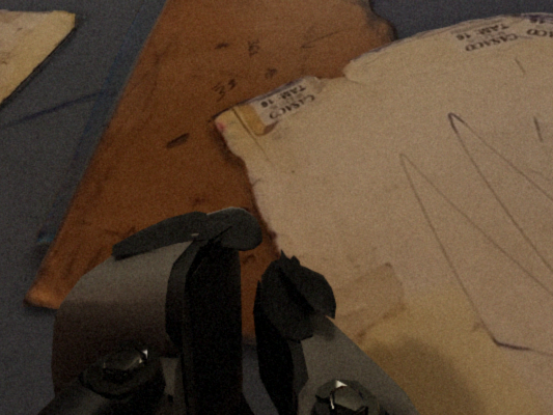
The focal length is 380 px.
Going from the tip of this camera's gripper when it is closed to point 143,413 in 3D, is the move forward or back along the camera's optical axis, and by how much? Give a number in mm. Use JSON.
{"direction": "back", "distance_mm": 60}

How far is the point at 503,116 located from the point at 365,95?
0.07 metres

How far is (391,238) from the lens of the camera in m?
0.17

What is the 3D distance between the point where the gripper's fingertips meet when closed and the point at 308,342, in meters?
0.03

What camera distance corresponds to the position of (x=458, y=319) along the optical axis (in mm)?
147

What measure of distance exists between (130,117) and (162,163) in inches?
1.77

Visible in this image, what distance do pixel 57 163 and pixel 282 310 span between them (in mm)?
207

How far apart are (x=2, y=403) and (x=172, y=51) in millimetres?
222

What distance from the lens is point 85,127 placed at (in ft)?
0.79

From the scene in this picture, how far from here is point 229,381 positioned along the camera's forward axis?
0.278ft

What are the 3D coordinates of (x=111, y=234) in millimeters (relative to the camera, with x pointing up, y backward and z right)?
(-14, -194, -85)

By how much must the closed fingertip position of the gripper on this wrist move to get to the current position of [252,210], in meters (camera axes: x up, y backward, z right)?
(0.020, -0.082, -0.006)

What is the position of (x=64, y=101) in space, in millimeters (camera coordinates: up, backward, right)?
(74, -258, -147)

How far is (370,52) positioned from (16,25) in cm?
29.7

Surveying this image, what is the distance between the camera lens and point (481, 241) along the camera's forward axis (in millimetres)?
161

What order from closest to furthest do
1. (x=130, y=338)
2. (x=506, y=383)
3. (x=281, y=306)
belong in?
(x=130, y=338) → (x=281, y=306) → (x=506, y=383)

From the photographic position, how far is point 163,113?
9.05 inches

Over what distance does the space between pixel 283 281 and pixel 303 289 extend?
1.1 centimetres

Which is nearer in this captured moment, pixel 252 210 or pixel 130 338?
pixel 130 338

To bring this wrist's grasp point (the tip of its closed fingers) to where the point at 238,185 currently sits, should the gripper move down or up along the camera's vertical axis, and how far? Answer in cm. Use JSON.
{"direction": "up", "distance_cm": 3.3}

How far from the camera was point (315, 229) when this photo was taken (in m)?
0.17

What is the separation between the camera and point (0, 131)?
253mm

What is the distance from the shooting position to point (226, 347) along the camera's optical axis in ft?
0.26

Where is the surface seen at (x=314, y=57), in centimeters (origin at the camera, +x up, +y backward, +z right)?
(9.2, -23.6, 2.3)

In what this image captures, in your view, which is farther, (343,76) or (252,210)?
(343,76)

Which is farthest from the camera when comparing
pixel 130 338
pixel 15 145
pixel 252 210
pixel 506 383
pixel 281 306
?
pixel 15 145
